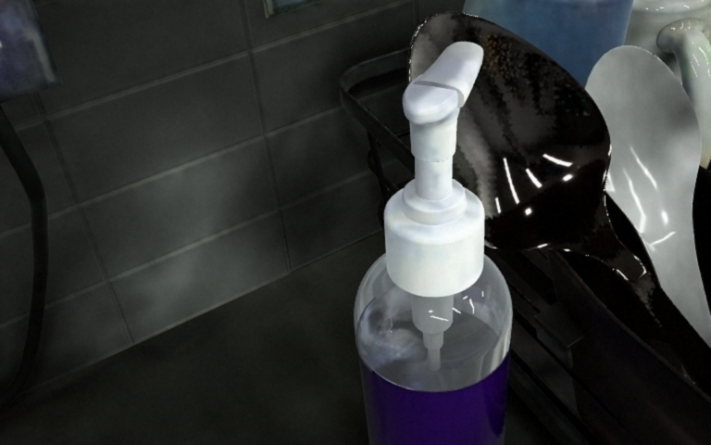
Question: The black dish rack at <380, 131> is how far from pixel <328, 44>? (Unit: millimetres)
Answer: roughly 72mm

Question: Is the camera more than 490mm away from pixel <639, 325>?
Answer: no

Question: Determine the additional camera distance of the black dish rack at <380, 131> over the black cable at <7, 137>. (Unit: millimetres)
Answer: roughly 95mm

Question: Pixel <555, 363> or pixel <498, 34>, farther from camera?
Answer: pixel <555, 363>

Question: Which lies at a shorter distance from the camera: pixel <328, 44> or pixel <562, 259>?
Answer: pixel <562, 259>

